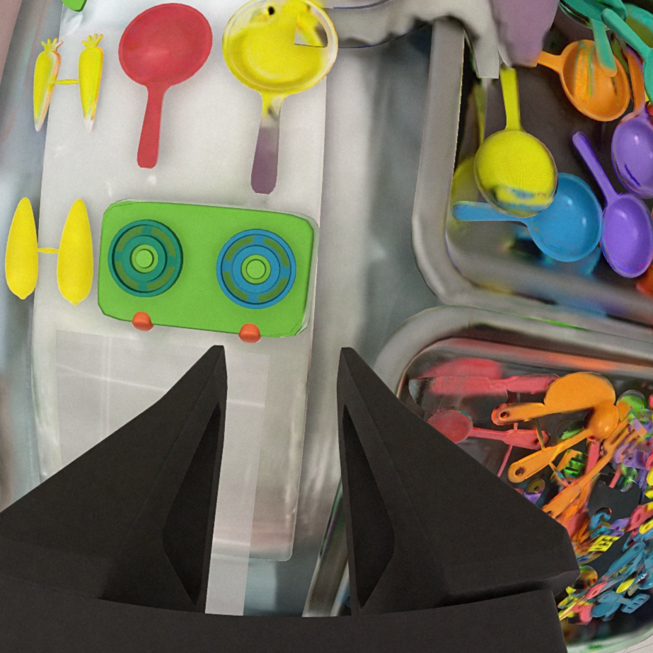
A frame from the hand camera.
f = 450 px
**I need to know whether the yellow toy pan at (499, 169) is less than 30 centimeters from the hand's fingertips. (yes/no)**
Yes

**Which side would I find the red toy pan at (185, 36) on relative to my fingers, left or right?**
Left

**Forward distance along the approach axis, fingertips to the point at (6, 31) in cm? A rough figure will do.**
13 centimeters

**With 5 centimeters more along my pointing direction, would I still be short of the red toy pan at (185, 36)? (yes/no)**
Yes

**Relative to my fingertips, how far to the side is the point at (552, 370) in cm? A rough figure will do.**
Right: 14 centimeters

**Measure how far the green toy stove at (272, 284) is from the gripper's fingertips. Give it in cm. A rough figure will do.**
6 centimeters

